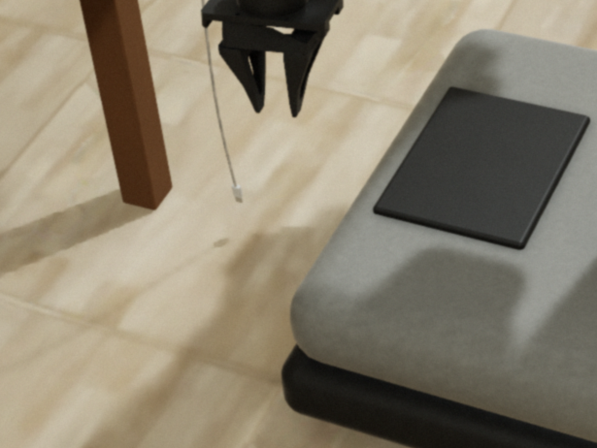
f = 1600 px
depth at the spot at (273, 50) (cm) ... 127
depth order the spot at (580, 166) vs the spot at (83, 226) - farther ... spot at (83, 226)
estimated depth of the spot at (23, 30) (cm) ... 211
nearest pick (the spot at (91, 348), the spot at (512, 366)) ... spot at (512, 366)
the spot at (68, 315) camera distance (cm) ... 171
